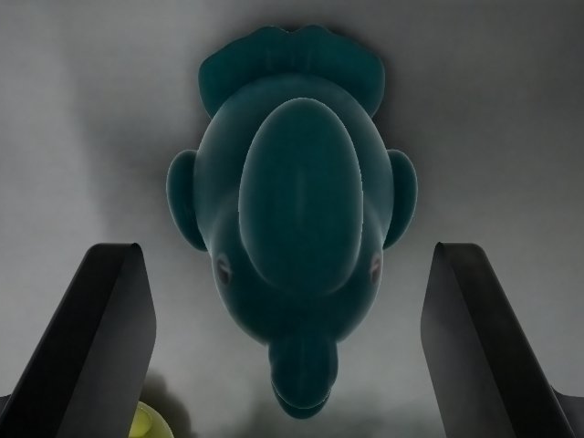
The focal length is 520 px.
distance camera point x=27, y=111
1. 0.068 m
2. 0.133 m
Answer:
2
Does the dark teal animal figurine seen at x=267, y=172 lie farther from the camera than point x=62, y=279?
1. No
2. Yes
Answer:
1
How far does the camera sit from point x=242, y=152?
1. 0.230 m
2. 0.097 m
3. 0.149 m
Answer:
2
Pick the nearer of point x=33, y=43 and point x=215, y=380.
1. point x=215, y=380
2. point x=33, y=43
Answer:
2
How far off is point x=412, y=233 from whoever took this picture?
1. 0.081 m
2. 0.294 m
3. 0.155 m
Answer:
3
